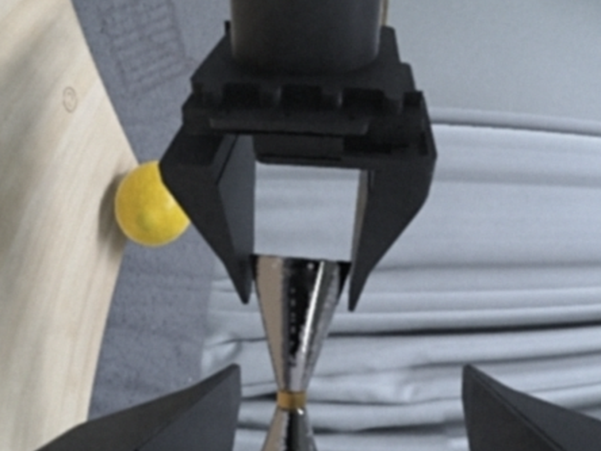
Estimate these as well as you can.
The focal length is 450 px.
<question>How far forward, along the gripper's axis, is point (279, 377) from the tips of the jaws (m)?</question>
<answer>~0.042 m</answer>
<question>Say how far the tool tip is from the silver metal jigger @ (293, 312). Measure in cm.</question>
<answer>~4.5 cm</answer>
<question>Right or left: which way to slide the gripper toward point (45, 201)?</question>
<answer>Left</answer>
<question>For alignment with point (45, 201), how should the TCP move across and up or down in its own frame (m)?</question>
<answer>0.192 m left; 0.071 m up</answer>
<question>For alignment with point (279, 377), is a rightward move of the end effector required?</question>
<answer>No</answer>
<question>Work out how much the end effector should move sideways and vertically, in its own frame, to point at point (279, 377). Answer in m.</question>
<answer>0.031 m left; 0.011 m down</answer>
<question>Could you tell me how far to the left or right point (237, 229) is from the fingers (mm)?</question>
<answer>46 mm left</answer>
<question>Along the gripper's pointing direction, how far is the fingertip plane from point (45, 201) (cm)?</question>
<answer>~8.7 cm</answer>
